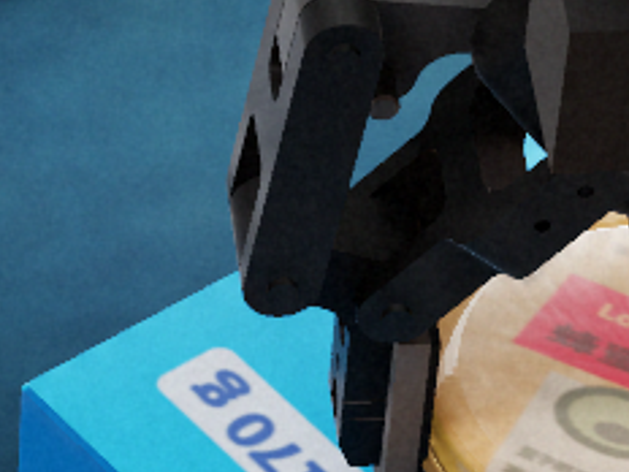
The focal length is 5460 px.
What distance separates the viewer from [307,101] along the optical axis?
2.605ft

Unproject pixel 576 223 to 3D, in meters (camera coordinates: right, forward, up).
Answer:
(0.039, 0.811, 0.002)

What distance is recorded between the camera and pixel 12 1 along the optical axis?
103.1 cm

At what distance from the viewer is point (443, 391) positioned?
2.798ft

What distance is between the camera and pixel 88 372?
2.906ft

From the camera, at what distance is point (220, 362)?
0.890 m

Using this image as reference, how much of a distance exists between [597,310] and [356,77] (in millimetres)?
93

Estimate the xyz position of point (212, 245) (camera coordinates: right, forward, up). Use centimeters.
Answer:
(-1.8, 98.8, -0.2)

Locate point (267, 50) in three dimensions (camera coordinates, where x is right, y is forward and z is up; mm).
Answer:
(-7, 812, 28)

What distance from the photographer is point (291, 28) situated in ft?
2.612

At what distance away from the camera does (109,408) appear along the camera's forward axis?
0.881 meters

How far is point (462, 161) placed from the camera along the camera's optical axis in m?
0.822

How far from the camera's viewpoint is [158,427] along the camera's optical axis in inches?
34.58
